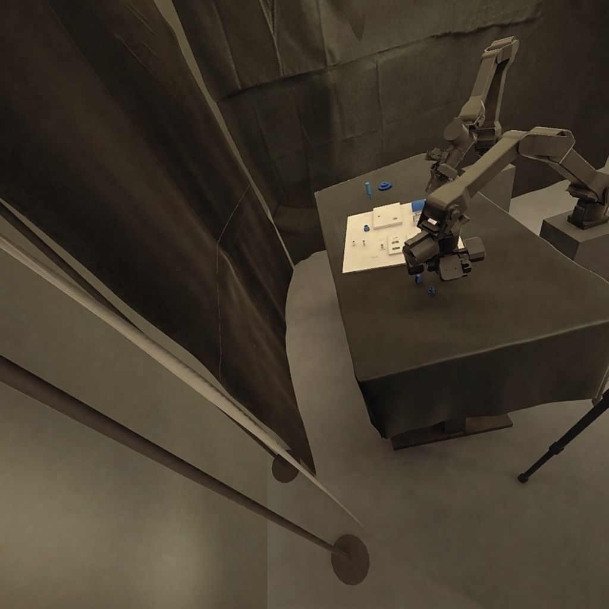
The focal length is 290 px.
> Determine the distance from point (x=483, y=496) to the light stand @ (x=565, y=438). [m] Just the number.
0.399
> Point (x=294, y=557) and point (x=590, y=578): distance, in m? Just the number.
0.927
> What distance is there between point (x=503, y=571) and point (x=328, y=307), in m? Just the number.
1.447
> Calculate the distance from point (x=565, y=583) to point (x=509, y=311). [m] Just the number.
0.866
> is the camera less than 2m away from the light stand @ (x=565, y=438)
(yes/no)
yes
> Tell me the distance from the viewpoint to point (x=483, y=496). [m] Just the number.
1.053
> Could you check if point (x=509, y=311) is closer to the camera than 0.3m? (yes/no)
no
